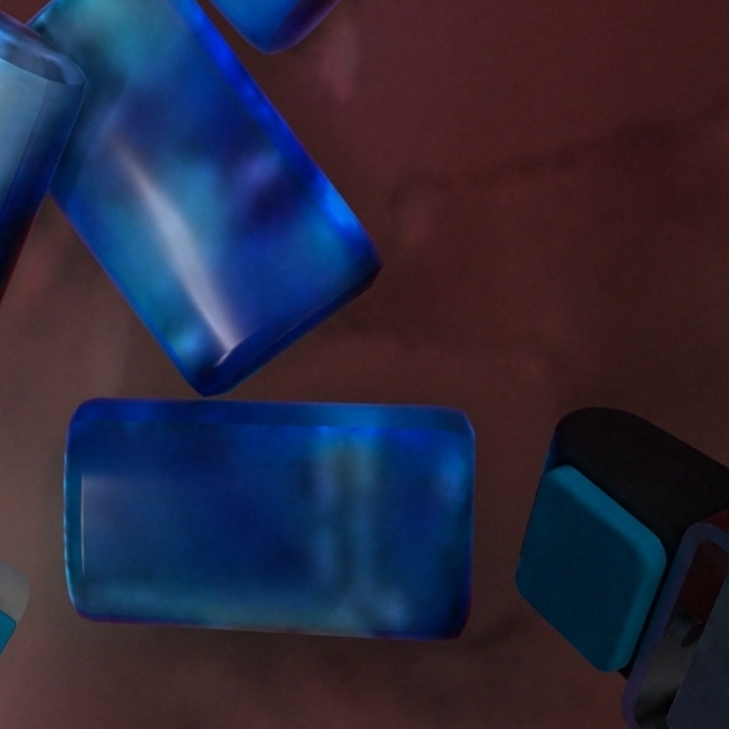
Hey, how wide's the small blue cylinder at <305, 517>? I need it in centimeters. 4 cm
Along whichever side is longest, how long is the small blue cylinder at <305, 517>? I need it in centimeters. 6 cm
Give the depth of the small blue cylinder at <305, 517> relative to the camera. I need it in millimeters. 167 mm
